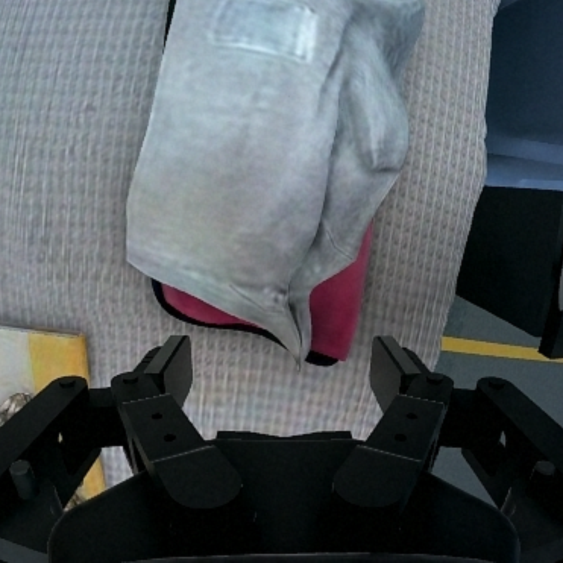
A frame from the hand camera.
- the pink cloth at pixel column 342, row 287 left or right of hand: right
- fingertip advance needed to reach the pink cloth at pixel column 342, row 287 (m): 0.097
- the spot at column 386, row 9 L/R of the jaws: right
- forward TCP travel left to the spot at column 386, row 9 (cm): 6.5
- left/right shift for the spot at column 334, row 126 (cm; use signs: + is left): -2.7
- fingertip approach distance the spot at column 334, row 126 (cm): 5.9
